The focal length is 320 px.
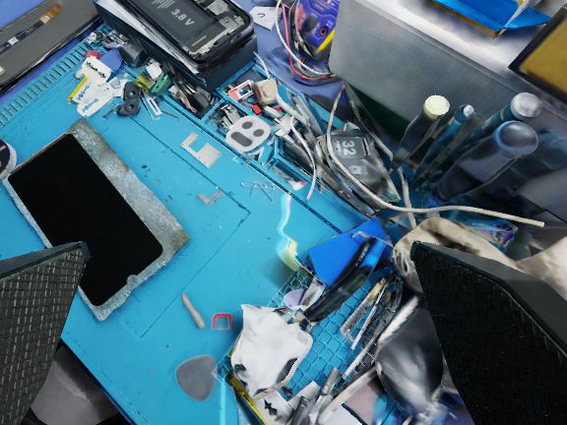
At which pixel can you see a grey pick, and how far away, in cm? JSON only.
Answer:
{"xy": [195, 379], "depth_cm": 24.9}

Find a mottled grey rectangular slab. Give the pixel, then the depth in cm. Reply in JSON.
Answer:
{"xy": [126, 184], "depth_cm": 29.1}

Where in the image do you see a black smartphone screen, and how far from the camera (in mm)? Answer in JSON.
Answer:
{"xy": [92, 202], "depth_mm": 283}

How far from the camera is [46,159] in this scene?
0.972 feet

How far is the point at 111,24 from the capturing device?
343 millimetres

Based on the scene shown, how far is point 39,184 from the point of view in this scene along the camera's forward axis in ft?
0.94

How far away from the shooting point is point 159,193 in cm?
30.0

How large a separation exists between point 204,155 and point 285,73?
5.03 inches

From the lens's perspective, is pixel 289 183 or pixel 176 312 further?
pixel 289 183

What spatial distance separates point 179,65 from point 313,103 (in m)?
0.14

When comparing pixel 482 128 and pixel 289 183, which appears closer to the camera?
pixel 482 128

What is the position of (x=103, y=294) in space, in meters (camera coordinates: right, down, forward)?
(-0.150, 0.068, 0.258)

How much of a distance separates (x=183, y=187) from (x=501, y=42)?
10.03 inches

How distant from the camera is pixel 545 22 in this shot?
18.6 centimetres

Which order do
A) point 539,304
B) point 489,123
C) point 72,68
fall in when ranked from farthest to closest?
1. point 72,68
2. point 489,123
3. point 539,304

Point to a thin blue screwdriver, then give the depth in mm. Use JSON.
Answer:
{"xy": [455, 128], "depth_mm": 210}

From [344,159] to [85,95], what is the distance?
278 mm

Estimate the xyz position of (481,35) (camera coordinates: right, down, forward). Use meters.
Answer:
(0.114, -0.102, 0.196)

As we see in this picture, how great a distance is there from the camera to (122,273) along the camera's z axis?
264 millimetres

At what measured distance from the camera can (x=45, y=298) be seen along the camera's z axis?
64mm

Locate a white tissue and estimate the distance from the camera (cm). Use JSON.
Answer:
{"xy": [272, 355], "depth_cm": 22.7}

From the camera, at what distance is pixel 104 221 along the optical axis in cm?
27.8
